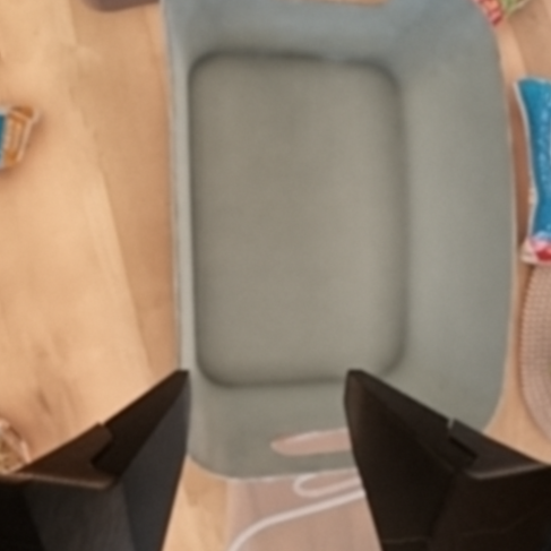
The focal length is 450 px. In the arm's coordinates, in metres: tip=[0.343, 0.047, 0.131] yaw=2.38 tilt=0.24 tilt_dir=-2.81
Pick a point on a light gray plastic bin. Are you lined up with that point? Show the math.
Light gray plastic bin: pixel (311, 231)
Going straight down, the gripper lands at: (224, 312)
Offset right in the image ≈ 0.046 m
Offset up in the image ≈ 0.042 m
Image right, in the arm's axes = (cos(yaw), sin(yaw)) = (cos(2.38), sin(2.38)) = (-0.724, 0.690)
Image up, in the arm's axes = (-sin(yaw), cos(yaw)) = (-0.690, -0.724)
Move = offset right × image right + offset up × image up = 0.046 × (-0.724, 0.690) + 0.042 × (-0.690, -0.724) = (-0.062, 0.001) m
New position = tip + move = (0.343, 0.047) + (-0.062, 0.001) = (0.281, 0.048) m
Length of the move = √((-0.062)² + 0.001²) = 0.062 m
Lined up (within 0.02 m)? 0.062 ≥ 0.02, so no
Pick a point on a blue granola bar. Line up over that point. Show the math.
Blue granola bar: pixel (550, 201)
Going straight down, the gripper lands at: (224, 312)
Offset right in the image ≈ 0.192 m
Offset up in the image ≈ 0.067 m
Image right, in the arm's axes = (cos(yaw), sin(yaw)) = (cos(2.38), sin(2.38)) = (-0.724, 0.690)
Image up, in the arm's axes = (-sin(yaw), cos(yaw)) = (-0.690, -0.724)
Move = offset right × image right + offset up × image up = 0.192 × (-0.724, 0.690) + 0.067 × (-0.690, -0.724) = (-0.185, 0.084) m
New position = tip + move = (0.343, 0.047) + (-0.185, 0.084) = (0.158, 0.131) m
Length of the move = √((-0.185)² + 0.084²) = 0.203 m
Lined up before moving (within 0.02 m)? 0.203 ≥ 0.02, so no
